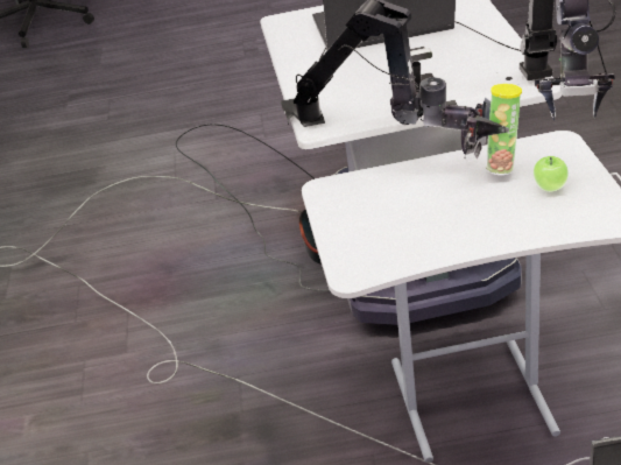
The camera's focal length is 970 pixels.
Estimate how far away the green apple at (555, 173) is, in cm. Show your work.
Real size: about 7.8 cm
Edge pixels: (533, 173), (568, 173)
Size in pixels = 568 - 533 = 35 px
Distance = focal length * real size / size in pixels = 970 * 7.8 / 35 = 216.2 cm
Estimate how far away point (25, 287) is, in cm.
337.5
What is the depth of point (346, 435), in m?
2.639
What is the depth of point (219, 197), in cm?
365.4
